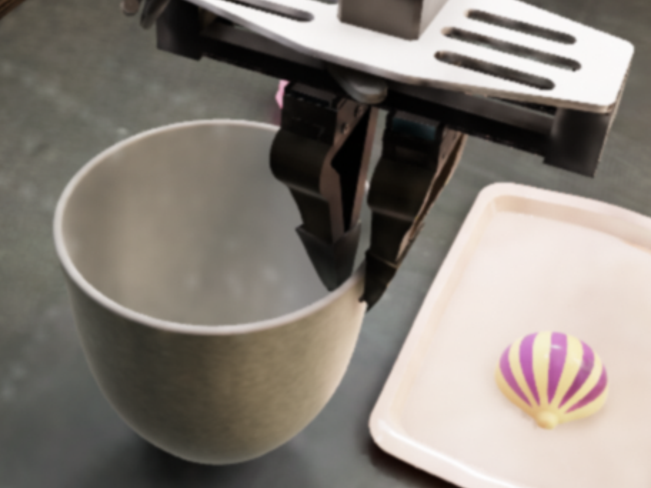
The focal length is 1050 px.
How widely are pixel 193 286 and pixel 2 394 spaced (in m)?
0.113

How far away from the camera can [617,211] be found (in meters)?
0.617

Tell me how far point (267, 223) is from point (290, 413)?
0.101 meters

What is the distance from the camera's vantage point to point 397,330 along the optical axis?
0.559 m

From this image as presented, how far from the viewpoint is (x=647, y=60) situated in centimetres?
76.6

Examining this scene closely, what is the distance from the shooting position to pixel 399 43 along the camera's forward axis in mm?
314

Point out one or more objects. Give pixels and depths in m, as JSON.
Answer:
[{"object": "pale pink tray", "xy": [463, 324], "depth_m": 0.560}]

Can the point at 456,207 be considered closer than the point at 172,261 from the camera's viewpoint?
No

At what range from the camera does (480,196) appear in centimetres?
62.5

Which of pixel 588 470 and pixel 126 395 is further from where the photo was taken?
pixel 588 470

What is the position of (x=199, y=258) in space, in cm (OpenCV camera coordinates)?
(-5.8, 0.7, 48.8)

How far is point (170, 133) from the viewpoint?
0.443m

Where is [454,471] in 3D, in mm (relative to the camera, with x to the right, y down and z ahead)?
(59, 103, 481)

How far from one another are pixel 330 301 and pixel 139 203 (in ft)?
0.399

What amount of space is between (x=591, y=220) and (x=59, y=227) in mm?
342

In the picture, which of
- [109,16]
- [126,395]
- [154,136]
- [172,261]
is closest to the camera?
[126,395]

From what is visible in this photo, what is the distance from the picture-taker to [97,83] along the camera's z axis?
71.9 centimetres

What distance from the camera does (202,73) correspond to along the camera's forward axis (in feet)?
2.402
